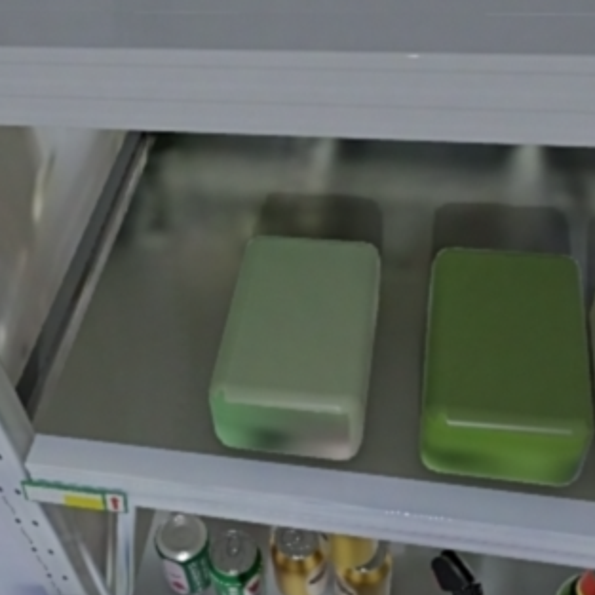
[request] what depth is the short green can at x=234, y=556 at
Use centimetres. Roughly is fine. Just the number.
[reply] 102
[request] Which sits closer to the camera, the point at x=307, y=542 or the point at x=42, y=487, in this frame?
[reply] point at x=42, y=487
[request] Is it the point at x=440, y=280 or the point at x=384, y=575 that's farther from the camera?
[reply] point at x=384, y=575
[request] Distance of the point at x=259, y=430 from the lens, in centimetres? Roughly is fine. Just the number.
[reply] 72
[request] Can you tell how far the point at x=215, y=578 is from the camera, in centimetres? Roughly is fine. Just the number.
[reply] 102
